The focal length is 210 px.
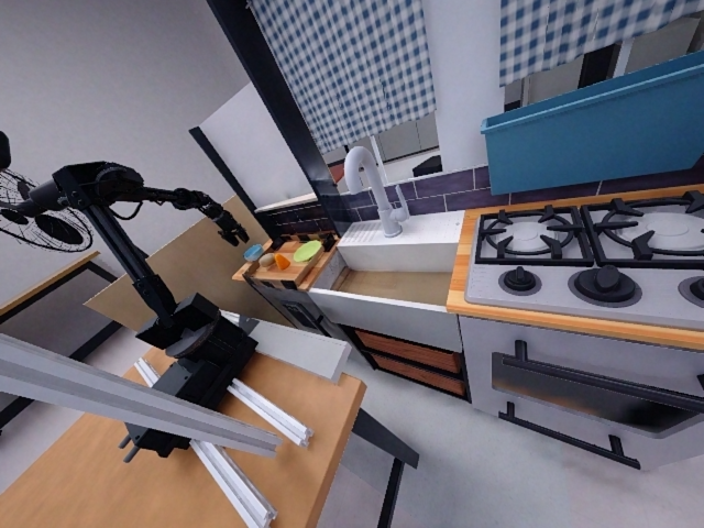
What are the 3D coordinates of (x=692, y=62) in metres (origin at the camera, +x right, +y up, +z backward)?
(0.399, 0.237, -0.245)

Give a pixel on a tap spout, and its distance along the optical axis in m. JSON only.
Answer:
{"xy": [361, 155], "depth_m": 0.389}

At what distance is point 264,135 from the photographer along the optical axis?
52.7 centimetres

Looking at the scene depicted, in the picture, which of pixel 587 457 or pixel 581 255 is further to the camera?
pixel 587 457

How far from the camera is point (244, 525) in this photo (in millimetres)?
246

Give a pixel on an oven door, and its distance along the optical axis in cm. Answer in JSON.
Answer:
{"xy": [512, 380], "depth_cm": 42.3}

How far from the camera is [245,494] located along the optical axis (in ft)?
0.820

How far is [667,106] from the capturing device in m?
0.247

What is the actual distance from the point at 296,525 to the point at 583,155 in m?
0.609

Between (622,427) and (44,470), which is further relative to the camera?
(44,470)

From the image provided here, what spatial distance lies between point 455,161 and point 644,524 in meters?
0.811

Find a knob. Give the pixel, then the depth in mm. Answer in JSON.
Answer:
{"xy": [515, 279], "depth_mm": 292}

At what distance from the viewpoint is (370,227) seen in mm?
609

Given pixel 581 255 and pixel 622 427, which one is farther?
pixel 622 427

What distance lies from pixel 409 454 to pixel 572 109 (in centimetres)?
75.9

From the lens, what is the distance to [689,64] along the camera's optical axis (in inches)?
9.72

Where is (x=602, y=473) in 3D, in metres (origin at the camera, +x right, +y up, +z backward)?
(0.565, -0.473, -0.472)

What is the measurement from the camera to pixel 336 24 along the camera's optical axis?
0.343 metres

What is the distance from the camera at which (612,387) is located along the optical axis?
0.241m

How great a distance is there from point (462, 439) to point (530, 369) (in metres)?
0.488
